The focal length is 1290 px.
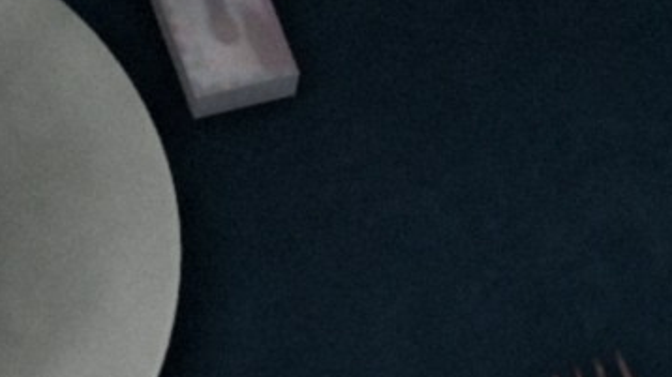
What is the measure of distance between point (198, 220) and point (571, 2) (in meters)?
0.137

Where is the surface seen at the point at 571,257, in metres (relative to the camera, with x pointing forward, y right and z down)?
(0.354, 0.064, 0.019)

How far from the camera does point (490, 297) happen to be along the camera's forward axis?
34.5cm

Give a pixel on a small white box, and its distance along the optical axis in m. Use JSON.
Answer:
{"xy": [233, 49], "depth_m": 0.359}

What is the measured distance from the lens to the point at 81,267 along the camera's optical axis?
1.061 feet

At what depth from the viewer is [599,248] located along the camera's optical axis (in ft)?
1.169

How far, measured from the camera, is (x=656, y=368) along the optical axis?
341mm

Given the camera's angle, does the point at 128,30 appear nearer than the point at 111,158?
No

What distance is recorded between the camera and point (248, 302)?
0.335 meters

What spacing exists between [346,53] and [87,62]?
3.03 inches

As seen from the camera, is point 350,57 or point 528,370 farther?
point 350,57

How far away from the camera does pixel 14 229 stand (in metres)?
0.332

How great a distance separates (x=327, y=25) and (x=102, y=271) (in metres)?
0.106

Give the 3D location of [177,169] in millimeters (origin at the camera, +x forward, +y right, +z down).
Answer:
(351, -43, -5)

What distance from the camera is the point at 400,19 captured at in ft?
1.262

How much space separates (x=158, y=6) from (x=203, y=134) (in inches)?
1.60

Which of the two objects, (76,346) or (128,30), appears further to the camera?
(128,30)

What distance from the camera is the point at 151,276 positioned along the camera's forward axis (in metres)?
0.317
